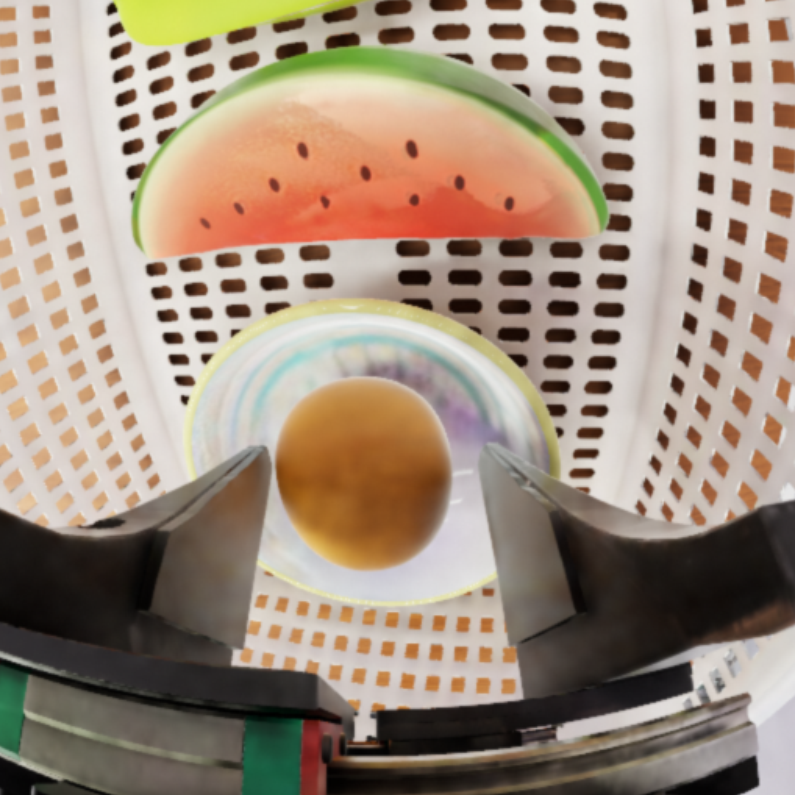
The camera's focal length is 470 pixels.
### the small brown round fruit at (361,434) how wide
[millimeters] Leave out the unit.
51

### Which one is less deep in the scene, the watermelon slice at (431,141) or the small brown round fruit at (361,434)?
watermelon slice

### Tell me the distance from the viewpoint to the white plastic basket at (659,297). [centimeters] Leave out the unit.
12.9

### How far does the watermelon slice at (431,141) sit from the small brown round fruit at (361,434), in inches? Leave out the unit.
2.9

